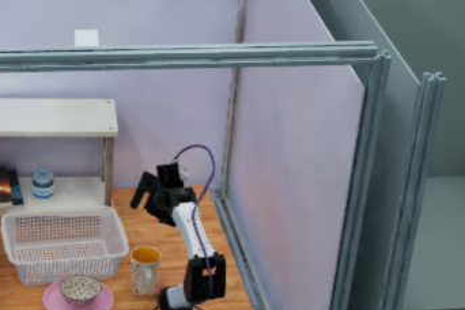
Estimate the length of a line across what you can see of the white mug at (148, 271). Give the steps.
True span ≈ 7.6 cm
Edge pixels: (131, 271), (158, 271)
Span in the image = 158 − 131 = 27 px
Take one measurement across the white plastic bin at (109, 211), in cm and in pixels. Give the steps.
True span ≈ 35.6 cm
Edge pixels: (4, 250), (127, 239)
Span in the image = √((127 − 4)² + (250 − 239)²) = 123 px
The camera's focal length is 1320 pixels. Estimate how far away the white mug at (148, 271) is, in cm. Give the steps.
Depth = focal length × true span / span in the image = 1320 × 7.6 / 27 = 371.6 cm
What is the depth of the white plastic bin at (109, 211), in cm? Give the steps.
Depth = focal length × true span / span in the image = 1320 × 35.6 / 123 = 382.0 cm
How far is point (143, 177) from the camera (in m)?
3.571
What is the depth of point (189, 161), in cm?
427.8
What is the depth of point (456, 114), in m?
4.338
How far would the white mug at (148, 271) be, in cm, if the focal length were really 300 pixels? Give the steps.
Depth = focal length × true span / span in the image = 300 × 7.6 / 27 = 84.4 cm
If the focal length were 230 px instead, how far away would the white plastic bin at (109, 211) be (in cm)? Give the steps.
Depth = focal length × true span / span in the image = 230 × 35.6 / 123 = 66.6 cm
